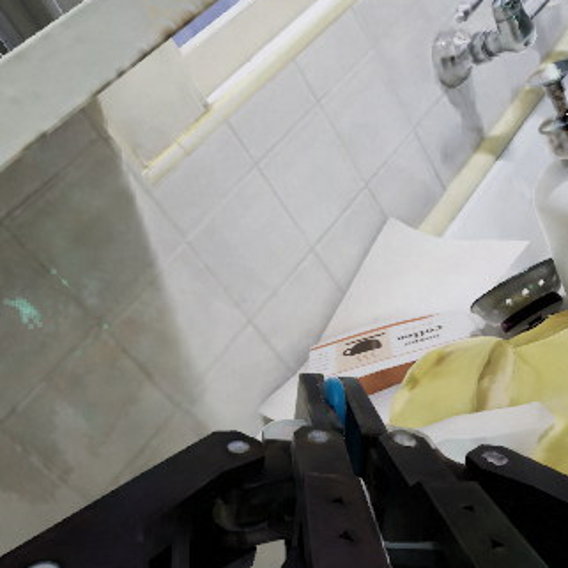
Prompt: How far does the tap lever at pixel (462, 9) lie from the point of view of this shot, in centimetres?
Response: about 60.8 centimetres

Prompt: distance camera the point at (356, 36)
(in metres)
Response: about 0.633 metres

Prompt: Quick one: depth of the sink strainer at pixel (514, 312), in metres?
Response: about 0.442 metres

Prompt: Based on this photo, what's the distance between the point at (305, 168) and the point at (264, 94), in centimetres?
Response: about 8.5 centimetres

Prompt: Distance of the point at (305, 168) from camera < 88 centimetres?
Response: yes

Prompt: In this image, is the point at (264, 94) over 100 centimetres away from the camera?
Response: no

